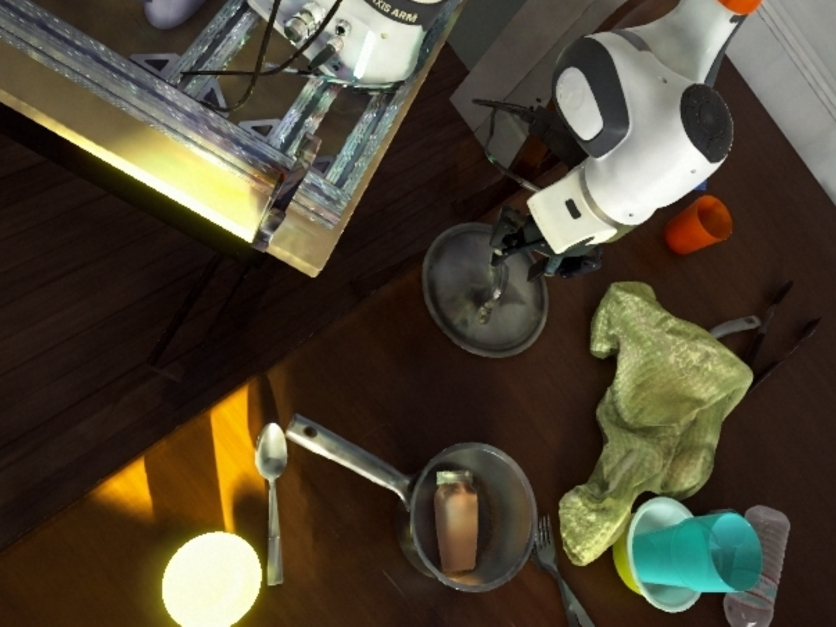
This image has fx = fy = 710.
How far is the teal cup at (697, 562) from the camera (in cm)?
79.6
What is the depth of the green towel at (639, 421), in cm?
99.5
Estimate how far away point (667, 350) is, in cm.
101.2
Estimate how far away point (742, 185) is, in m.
1.328
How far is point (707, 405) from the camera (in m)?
1.010
